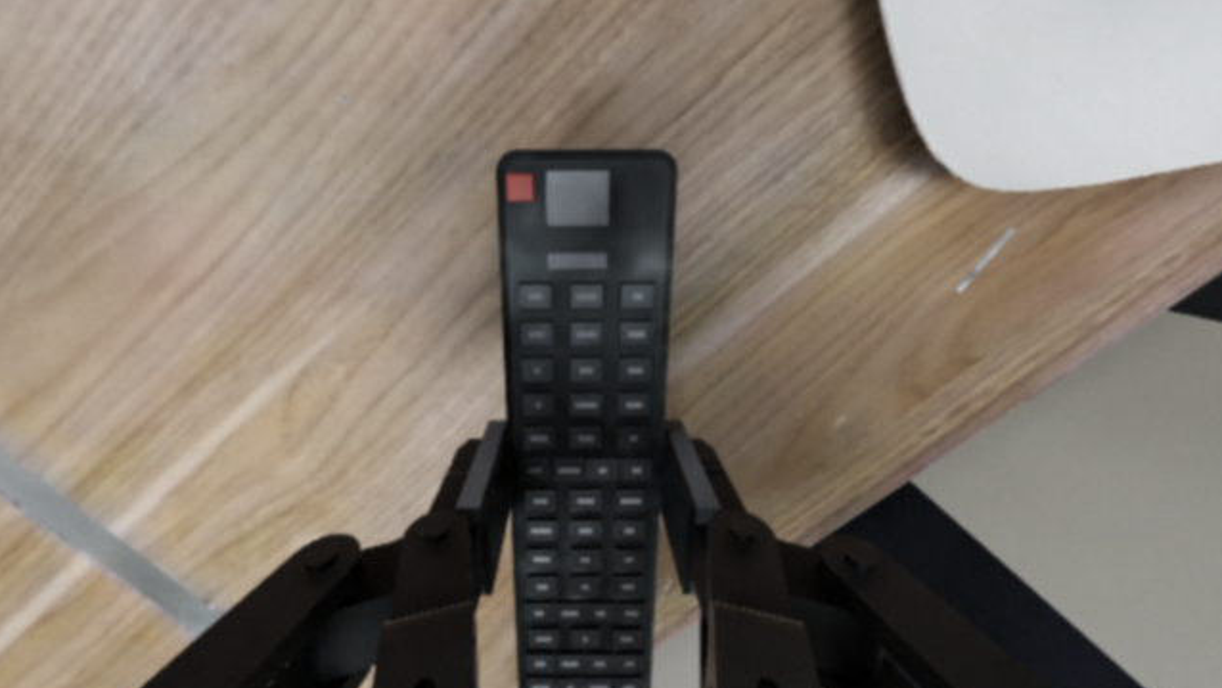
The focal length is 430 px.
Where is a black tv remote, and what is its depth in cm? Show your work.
Location: (562, 299)
Edges: (507, 428), (664, 428)
Size in the image = 664 - 507 = 157 px
Real size ≈ 4.0 cm
Depth = focal length × real size / size in the image = 430 × 4.0 / 157 = 11.0 cm
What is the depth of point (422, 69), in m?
0.151
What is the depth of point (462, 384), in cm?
17.9
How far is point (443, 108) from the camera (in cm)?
15.4
